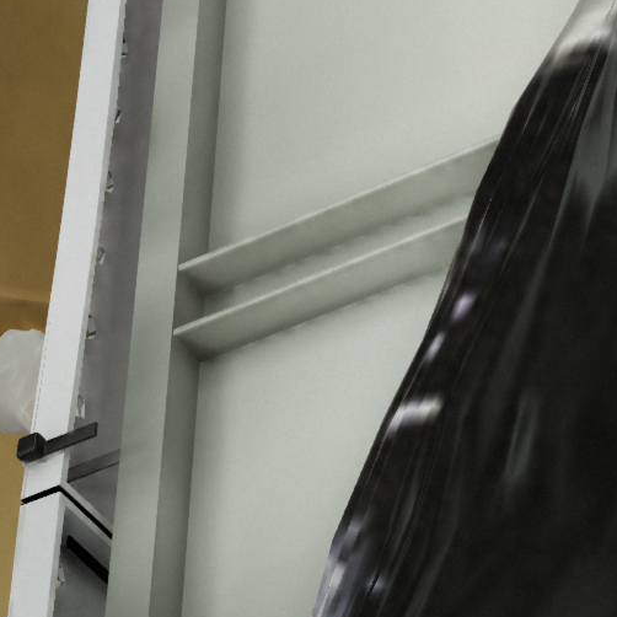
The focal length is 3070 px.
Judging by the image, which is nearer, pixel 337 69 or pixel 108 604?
pixel 108 604

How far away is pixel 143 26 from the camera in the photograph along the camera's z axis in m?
0.839

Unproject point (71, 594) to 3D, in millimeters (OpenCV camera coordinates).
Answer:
(-55, 66, 708)

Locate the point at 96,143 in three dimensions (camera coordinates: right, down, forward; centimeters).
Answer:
(-5.4, -4.2, 77.8)

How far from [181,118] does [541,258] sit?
159 millimetres

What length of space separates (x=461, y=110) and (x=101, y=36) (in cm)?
11.5

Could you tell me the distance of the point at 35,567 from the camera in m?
0.690

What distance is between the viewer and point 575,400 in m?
0.619

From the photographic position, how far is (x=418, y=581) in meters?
0.615

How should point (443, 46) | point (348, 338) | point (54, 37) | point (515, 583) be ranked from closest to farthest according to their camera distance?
point (515, 583), point (348, 338), point (443, 46), point (54, 37)

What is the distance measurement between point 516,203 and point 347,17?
0.455 ft

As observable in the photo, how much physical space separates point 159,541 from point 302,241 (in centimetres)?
8.8

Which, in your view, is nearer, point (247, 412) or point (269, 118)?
point (247, 412)

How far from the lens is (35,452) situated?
70.8 cm

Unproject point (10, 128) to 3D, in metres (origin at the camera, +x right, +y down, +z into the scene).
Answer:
(-0.104, -0.063, 1.071)

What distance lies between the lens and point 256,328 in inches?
28.62

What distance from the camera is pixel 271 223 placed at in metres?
0.755

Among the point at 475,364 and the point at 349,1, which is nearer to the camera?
the point at 475,364

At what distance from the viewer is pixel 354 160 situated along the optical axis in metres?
0.752

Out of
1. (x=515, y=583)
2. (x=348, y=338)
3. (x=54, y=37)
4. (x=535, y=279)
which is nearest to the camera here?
(x=515, y=583)

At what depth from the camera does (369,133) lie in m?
0.755

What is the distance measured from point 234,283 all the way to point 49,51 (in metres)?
0.306

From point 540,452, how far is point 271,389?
114mm
